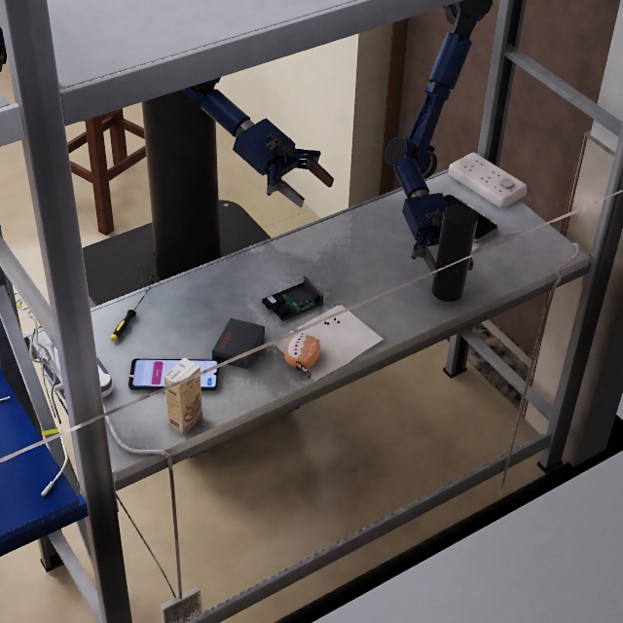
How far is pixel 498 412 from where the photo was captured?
10.179ft

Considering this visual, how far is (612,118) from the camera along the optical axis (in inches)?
91.83

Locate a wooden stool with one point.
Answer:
(101,171)

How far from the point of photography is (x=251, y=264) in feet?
7.969

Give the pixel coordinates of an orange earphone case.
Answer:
(297, 348)

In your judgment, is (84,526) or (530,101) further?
(530,101)

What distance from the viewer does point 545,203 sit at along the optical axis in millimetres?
2946

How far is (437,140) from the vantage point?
325.5 centimetres

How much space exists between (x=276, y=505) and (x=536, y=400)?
0.691 meters

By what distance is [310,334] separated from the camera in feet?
7.480

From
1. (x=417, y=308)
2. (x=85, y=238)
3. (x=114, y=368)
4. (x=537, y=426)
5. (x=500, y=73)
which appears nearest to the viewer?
(x=114, y=368)

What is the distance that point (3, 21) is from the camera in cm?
139.9

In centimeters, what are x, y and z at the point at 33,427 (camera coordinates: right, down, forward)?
(-49.8, 20.8, 211.1)

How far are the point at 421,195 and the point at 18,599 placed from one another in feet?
4.186

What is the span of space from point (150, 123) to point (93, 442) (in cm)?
87.1

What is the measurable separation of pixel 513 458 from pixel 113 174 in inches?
58.41

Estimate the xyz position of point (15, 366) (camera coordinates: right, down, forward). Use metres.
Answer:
(-0.579, 0.107, 2.301)

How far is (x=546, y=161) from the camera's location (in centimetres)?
288.1

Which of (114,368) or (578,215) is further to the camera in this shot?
(578,215)
